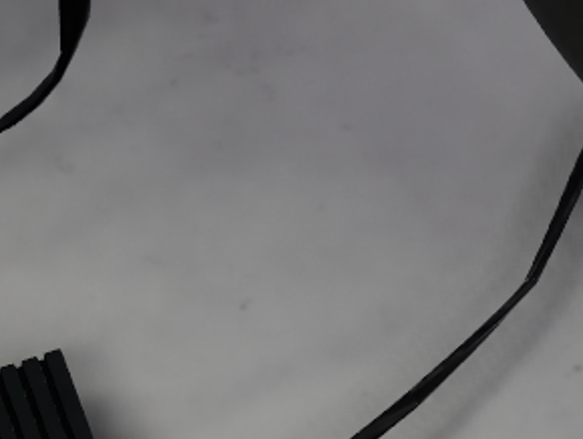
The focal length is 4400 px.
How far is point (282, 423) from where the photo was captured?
79.8 centimetres

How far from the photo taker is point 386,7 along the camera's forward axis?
83.0 cm

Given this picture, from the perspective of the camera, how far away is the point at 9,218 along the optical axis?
81.0 cm

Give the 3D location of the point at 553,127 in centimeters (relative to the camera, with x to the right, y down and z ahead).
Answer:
(4.9, -1.7, 82.2)

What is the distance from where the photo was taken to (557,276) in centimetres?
81.1

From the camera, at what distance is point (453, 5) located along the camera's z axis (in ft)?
2.726

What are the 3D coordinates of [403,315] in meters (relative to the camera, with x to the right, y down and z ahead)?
(0.020, 0.018, 0.807)

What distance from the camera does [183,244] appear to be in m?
0.810

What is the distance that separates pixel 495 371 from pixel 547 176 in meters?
0.040

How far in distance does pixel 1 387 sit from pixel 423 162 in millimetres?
99

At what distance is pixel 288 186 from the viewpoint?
0.815 meters

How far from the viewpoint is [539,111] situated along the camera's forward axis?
82.4 cm

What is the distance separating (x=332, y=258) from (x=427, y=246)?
0.018 metres

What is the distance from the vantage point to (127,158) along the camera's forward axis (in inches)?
32.12

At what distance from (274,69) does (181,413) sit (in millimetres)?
71

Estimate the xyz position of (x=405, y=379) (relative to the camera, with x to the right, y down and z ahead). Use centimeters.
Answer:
(2.1, 2.9, 80.2)
